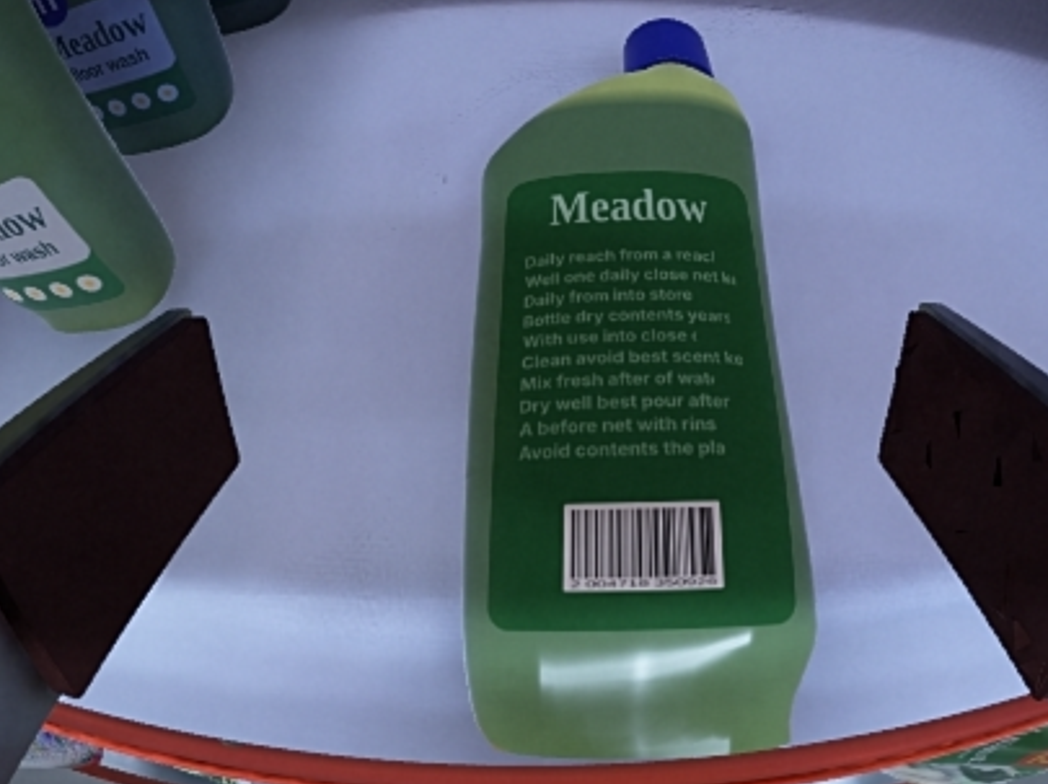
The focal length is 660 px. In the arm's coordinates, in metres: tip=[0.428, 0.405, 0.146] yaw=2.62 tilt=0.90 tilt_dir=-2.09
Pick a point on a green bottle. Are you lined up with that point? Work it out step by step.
Green bottle: pixel (619, 492)
Going straight down, the gripper lands at: (559, 521)
Offset right in the image ≈ 0.012 m
Offset up in the image ≈ 0.005 m
Image right, in the arm's axes = (cos(yaw), sin(yaw)) = (cos(2.62), sin(2.62)) = (-0.867, 0.498)
Image up, in the arm's axes = (-sin(yaw), cos(yaw)) = (-0.498, -0.867)
Move = offset right · image right + offset up · image up = 0.012 · (-0.867, 0.498) + 0.005 · (-0.498, -0.867) = (-0.013, 0.002) m
Target = tip + move = (0.428, 0.405) + (-0.013, 0.002) = (0.415, 0.407) m
Length of the move = √((-0.013)² + 0.002²) = 0.013 m
Lined up (within 0.02 m)? 0.013 < 0.02, so yes
